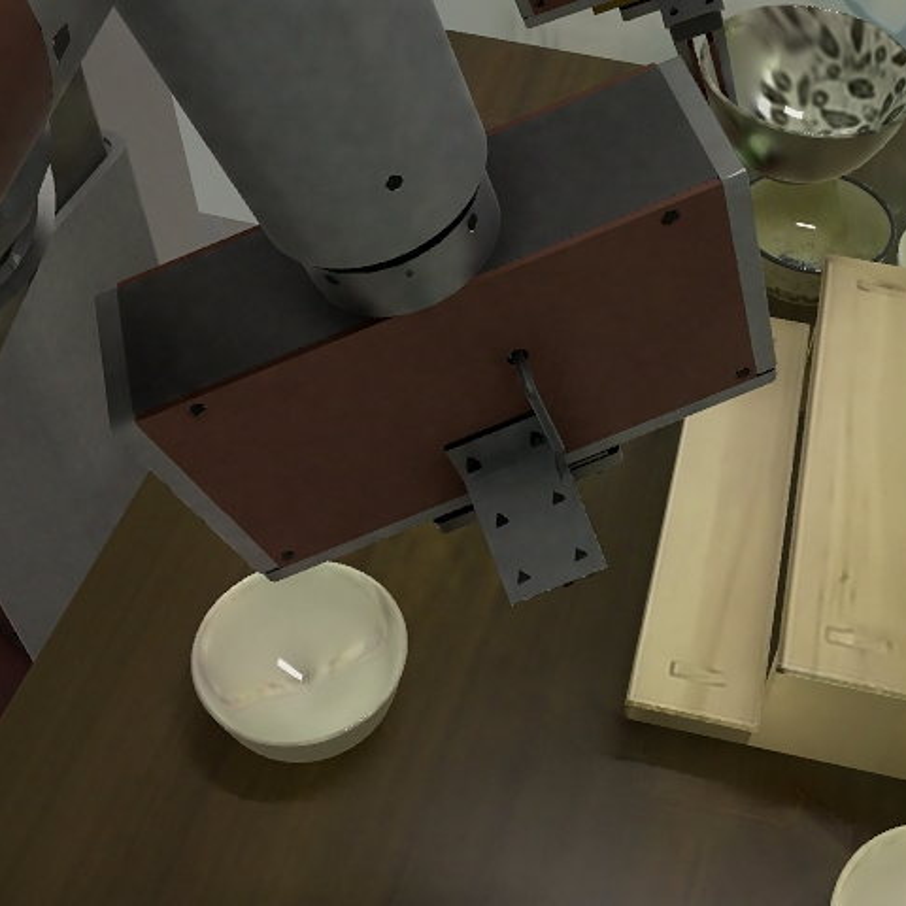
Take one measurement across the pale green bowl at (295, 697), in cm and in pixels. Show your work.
Real size: about 10.7 cm
Edges: (228, 732), (377, 583)
Size in pixels = sqrt((377 - 228)^2 + (732 - 583)^2) = 211 px
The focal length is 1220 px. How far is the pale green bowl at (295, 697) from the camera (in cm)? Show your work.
Depth = focal length * real size / size in pixels = 1220 * 10.7 / 211 = 61.9 cm
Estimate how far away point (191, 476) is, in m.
0.29
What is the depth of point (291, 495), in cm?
31.0
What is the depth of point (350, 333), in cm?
26.9
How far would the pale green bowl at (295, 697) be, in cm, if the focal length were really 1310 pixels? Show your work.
Depth = focal length * real size / size in pixels = 1310 * 10.7 / 211 = 66.4 cm
